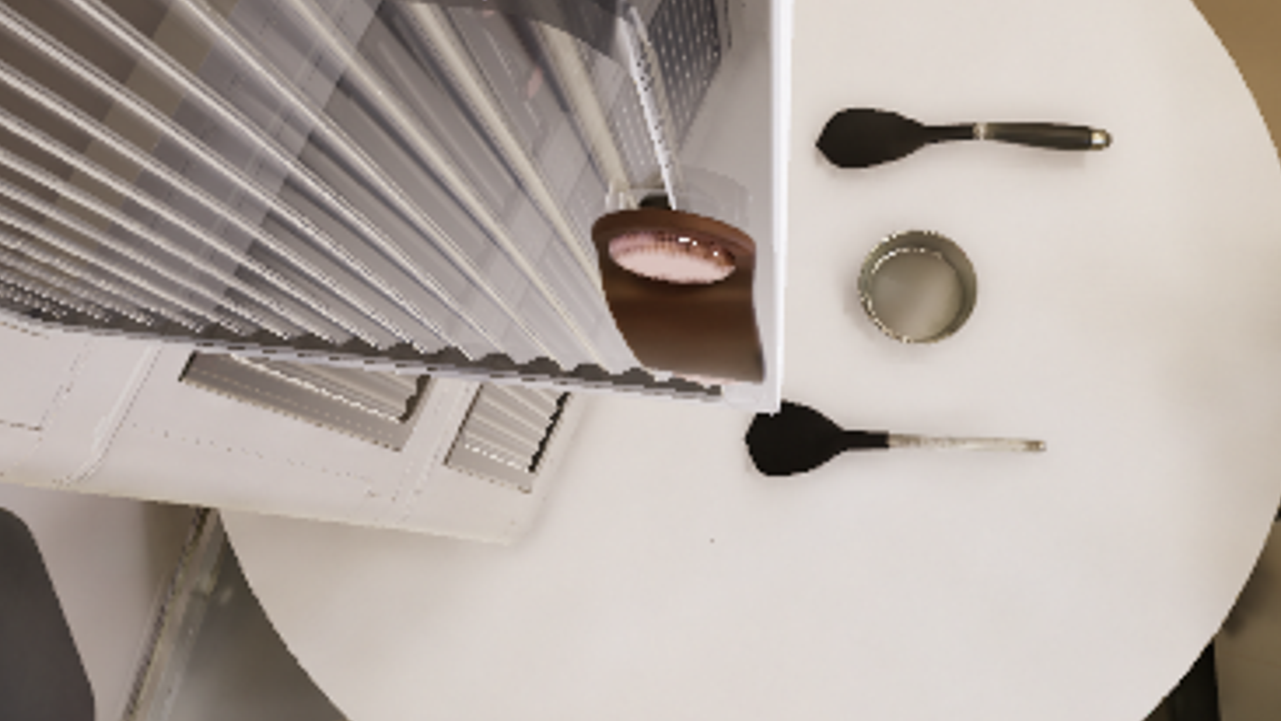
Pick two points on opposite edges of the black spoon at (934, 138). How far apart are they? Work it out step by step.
Actual span: about 23.7 cm
Edge pixels: (819, 138), (1113, 138)
Apparent span = 1113 - 819 = 294 px
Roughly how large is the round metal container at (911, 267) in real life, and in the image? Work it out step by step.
Actual span: about 9.5 cm
Edge pixels: (857, 288), (975, 288)
Apparent span = 975 - 857 = 118 px
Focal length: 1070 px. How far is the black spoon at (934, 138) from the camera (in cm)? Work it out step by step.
Distance from the camera = focal length * actual span / apparent span = 1070 * 23.7 / 294 = 86.3 cm
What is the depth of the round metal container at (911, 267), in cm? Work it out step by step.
Distance from the camera = focal length * actual span / apparent span = 1070 * 9.5 / 118 = 86.1 cm
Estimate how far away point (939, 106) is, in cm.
91.3
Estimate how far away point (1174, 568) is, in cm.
82.1
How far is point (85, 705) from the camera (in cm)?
7.1
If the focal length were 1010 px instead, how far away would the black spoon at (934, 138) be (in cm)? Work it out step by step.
Distance from the camera = focal length * actual span / apparent span = 1010 * 23.7 / 294 = 81.4 cm
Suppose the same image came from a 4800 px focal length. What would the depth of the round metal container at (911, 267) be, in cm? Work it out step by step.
Distance from the camera = focal length * actual span / apparent span = 4800 * 9.5 / 118 = 386.4 cm
